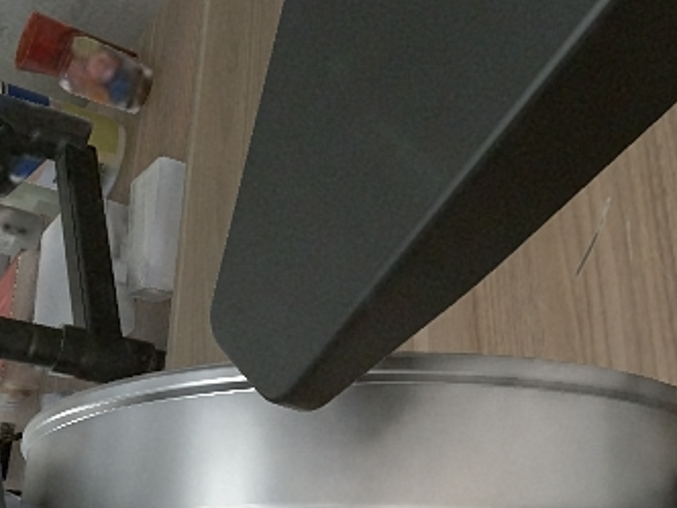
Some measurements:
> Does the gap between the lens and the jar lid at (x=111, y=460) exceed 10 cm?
No
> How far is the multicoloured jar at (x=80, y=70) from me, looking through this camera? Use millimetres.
Along the camera's viewing axis, the multicoloured jar at (x=80, y=70) is 1072 mm out.
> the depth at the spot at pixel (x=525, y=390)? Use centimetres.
The camera sees the spot at pixel (x=525, y=390) at a depth of 7.7 cm.
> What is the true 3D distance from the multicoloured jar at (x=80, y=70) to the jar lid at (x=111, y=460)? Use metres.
The straight-line distance between the multicoloured jar at (x=80, y=70) and the jar lid at (x=111, y=460) is 1.057 m.
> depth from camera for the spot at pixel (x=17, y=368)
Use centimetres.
From the viewpoint of this photo, the spot at pixel (x=17, y=368) is 118.0 cm away.
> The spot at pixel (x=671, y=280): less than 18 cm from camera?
No
